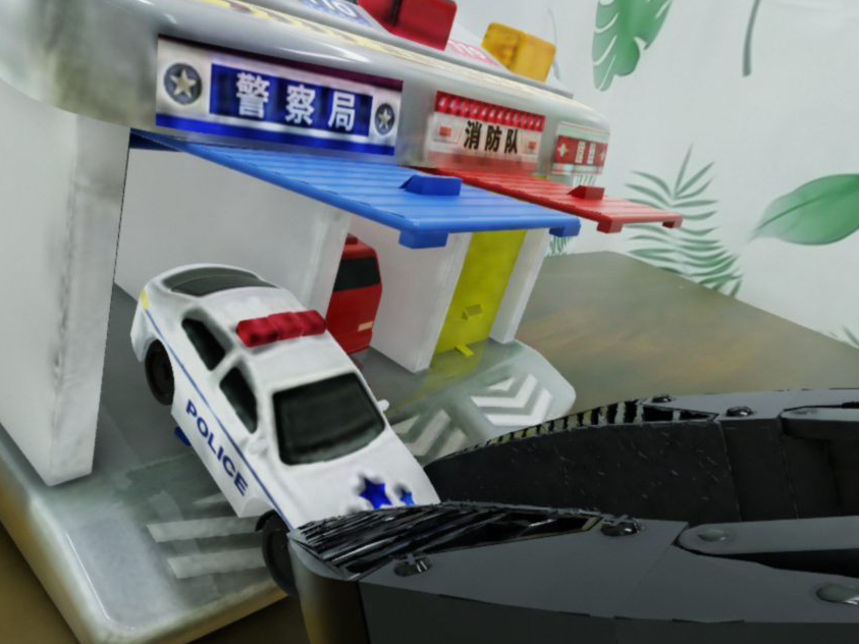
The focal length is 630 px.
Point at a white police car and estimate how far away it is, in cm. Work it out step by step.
Pixel: (226, 395)
Edge pixels: (198, 455), (349, 357)
Apparent size = sqrt((349 - 198)^2 + (455 - 357)^2) = 180 px
Physical size ≈ 4.3 cm
Depth = focal length * physical size / apparent size = 630 * 4.3 / 180 = 15.1 cm
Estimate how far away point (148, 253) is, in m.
0.239
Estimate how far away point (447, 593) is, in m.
0.066
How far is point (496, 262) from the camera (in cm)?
27.9
